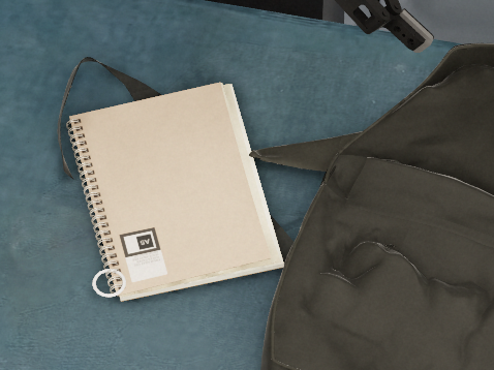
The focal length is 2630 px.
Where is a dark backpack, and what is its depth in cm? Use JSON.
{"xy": [419, 241], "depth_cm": 235.3}
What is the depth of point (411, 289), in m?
2.316
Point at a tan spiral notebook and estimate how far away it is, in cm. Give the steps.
Location: (211, 215)
Opposite edges: (90, 210), (257, 173)
Apparent size = √((257 − 90)² + (210 − 173)²) = 171 px
Real size ≈ 15.7 cm
Depth = focal length × real size ÷ apparent size = 2630 × 15.7 ÷ 171 = 241.5 cm
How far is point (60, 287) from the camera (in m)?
2.358
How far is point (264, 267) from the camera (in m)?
2.357
